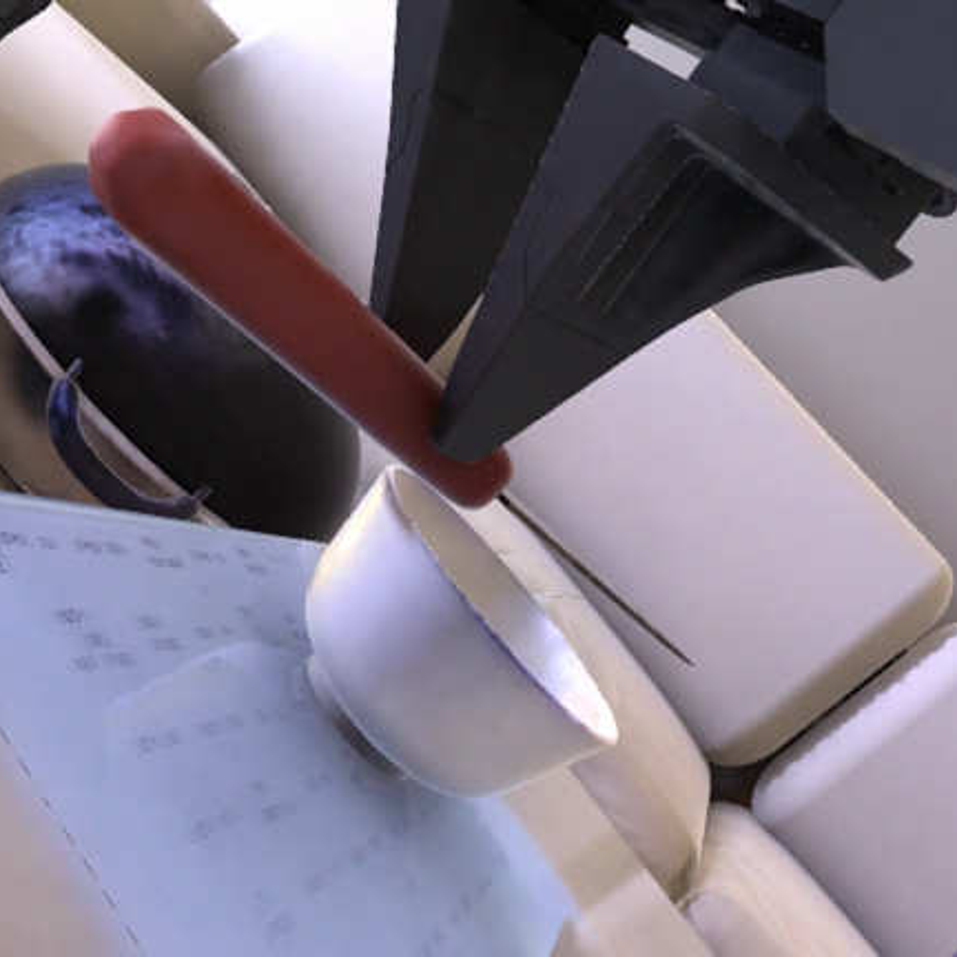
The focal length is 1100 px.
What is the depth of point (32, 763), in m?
0.232
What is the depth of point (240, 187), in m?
0.155
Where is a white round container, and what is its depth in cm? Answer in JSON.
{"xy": [453, 643], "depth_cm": 34.4}
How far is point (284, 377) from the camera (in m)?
0.717
